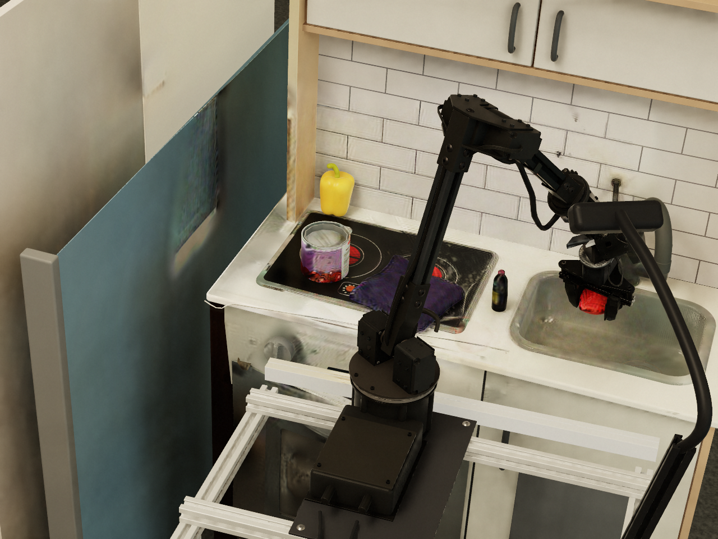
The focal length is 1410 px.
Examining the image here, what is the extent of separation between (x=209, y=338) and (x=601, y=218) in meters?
1.04

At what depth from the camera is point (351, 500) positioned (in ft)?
4.73

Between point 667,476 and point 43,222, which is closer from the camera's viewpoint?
point 667,476

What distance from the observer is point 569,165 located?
1836mm

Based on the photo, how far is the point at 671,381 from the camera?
5.521 ft

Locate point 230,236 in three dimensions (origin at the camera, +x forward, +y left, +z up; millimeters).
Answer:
(2219, 202, 53)

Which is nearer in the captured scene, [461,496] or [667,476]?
[667,476]

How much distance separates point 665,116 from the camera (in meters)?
1.75

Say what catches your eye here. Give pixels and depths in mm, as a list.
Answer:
- dark bottle (498, 282): 1763 mm
- yellow bell pepper (333, 196): 1930 mm

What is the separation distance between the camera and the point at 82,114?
1.93 meters

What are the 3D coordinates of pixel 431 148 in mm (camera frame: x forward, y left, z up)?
(1892, -98, 163)

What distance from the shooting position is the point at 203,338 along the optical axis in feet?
7.24

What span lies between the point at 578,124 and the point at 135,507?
0.87 meters

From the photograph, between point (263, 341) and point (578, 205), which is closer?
point (578, 205)

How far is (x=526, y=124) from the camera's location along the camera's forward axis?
141.2cm

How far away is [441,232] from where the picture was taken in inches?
57.18

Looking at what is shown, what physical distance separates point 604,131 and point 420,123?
0.25 metres

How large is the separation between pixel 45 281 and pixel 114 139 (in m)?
0.43
